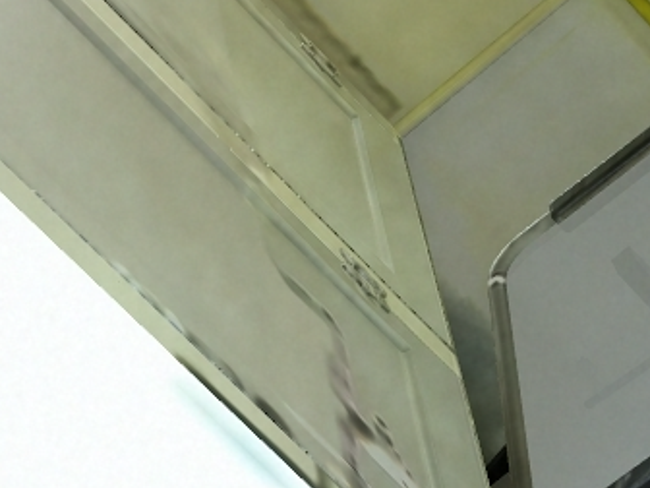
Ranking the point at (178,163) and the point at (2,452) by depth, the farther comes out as the point at (178,163).
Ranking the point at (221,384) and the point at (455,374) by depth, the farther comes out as the point at (455,374).
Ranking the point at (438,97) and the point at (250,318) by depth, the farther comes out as the point at (438,97).
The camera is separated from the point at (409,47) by 269 cm.
